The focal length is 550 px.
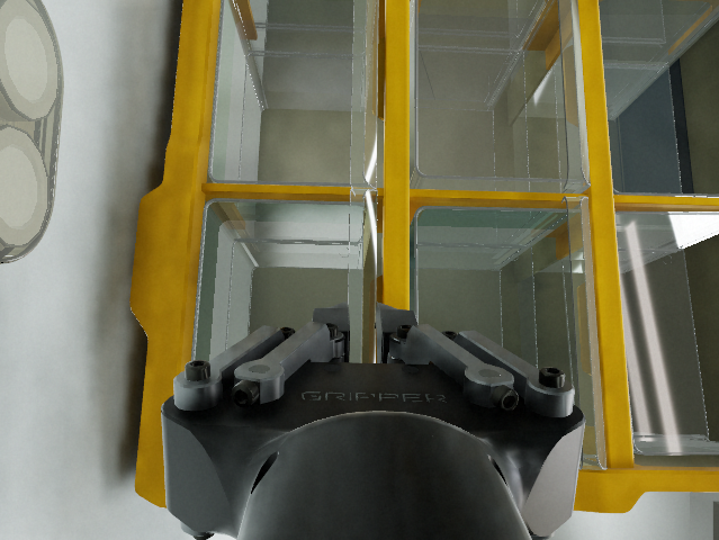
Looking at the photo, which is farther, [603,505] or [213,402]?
[603,505]

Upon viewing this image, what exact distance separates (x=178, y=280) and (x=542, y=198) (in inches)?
6.59

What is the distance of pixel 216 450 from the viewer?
108 millimetres

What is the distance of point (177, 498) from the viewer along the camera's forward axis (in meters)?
0.118

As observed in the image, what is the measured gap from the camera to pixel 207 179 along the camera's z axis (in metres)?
0.267

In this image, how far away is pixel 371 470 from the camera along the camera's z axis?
0.252ft

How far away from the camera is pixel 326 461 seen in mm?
82

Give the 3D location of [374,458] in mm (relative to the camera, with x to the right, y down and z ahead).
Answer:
(2, 27, 80)

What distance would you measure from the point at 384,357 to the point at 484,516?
105 millimetres

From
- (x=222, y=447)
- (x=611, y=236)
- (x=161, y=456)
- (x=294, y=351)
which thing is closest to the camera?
(x=222, y=447)

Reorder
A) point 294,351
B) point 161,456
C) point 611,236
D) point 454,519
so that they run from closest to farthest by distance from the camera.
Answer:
point 454,519, point 294,351, point 161,456, point 611,236

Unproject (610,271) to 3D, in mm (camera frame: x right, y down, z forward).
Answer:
(112, 1, 248)

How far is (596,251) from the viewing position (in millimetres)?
249

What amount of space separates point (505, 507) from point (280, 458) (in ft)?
0.119

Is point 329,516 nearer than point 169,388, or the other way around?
point 329,516

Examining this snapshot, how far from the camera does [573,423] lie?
0.385ft

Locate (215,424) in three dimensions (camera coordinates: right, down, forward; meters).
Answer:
(-0.029, 0.031, 0.112)

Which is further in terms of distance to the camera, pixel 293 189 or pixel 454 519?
pixel 293 189

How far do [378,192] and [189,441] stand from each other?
0.540 ft

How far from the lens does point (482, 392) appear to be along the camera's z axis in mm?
121

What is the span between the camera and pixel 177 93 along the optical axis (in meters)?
0.255

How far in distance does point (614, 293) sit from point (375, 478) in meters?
0.204

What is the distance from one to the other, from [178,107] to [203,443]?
189 mm
